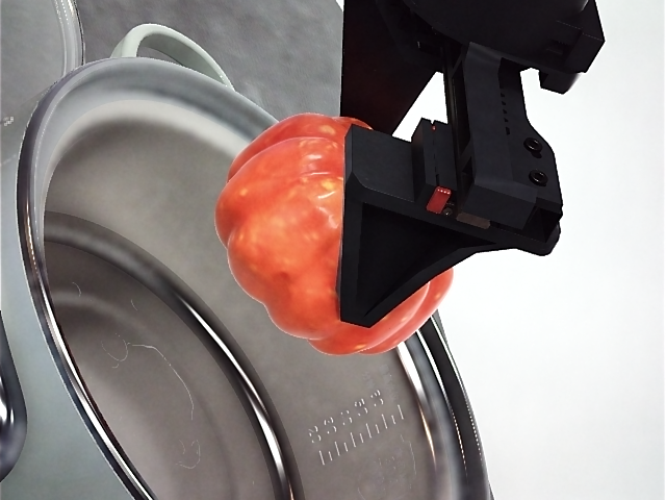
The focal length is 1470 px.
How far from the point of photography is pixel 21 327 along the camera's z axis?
0.429m

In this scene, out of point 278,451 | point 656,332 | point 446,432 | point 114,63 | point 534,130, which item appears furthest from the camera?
point 656,332

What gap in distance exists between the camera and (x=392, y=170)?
0.389 meters

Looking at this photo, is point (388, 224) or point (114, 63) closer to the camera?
point (388, 224)

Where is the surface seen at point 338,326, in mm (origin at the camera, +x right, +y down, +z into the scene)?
(2, 24, 461)

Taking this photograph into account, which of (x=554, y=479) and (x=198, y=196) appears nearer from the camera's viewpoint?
(x=198, y=196)

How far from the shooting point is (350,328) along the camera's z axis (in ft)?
1.520

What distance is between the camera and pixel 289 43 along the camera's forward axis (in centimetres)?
99.7

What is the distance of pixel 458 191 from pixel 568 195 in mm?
559

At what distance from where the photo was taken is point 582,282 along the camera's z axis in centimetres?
89.8

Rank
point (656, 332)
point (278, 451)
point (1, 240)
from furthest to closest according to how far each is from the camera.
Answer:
point (656, 332)
point (278, 451)
point (1, 240)

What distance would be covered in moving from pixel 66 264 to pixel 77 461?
0.612 ft

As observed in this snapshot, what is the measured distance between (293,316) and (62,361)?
0.076m

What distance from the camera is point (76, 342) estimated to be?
572 millimetres

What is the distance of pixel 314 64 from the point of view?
1011mm

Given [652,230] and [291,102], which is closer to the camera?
[652,230]

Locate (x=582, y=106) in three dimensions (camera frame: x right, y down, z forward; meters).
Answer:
(0.160, -0.092, 0.942)

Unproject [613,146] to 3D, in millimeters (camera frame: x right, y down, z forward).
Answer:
(175, -65, 916)

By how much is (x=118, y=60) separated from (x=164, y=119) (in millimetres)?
40

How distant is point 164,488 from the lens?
56.8cm

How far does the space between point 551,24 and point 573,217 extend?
524mm

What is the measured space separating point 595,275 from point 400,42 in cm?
49.0

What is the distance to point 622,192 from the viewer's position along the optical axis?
2.954 feet
